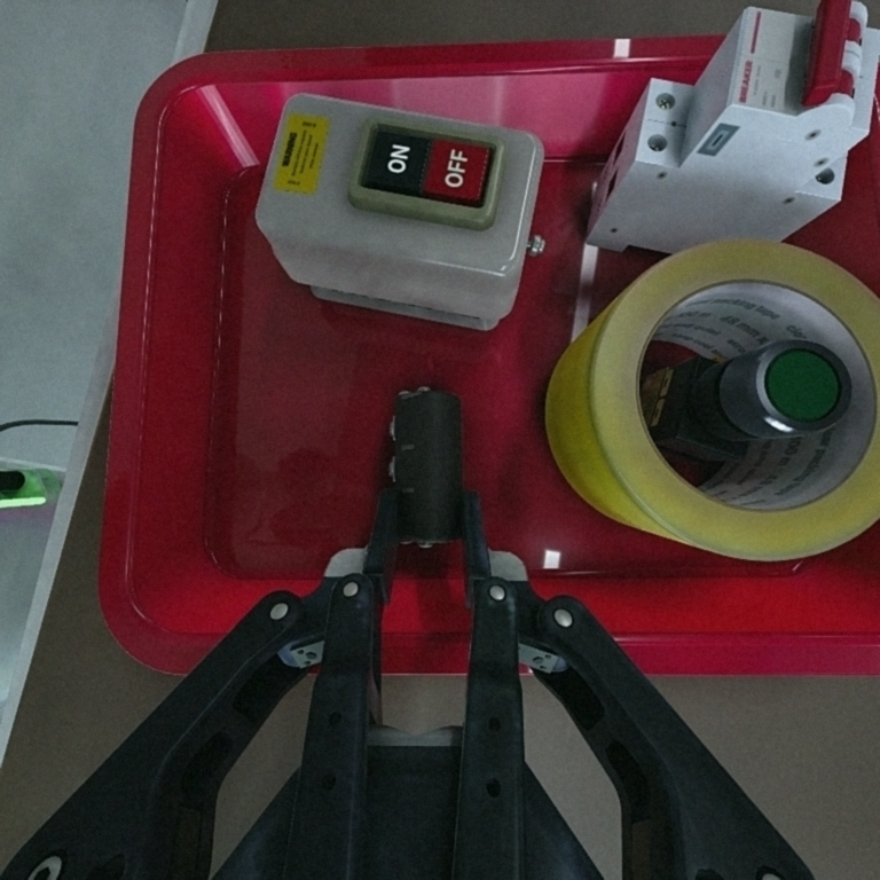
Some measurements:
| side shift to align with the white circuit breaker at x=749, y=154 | 111 mm to the right |
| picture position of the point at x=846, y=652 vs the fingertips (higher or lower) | lower |
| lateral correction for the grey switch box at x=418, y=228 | 3 mm to the left |
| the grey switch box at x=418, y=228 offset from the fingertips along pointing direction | 44 mm |
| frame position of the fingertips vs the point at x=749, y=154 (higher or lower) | lower |
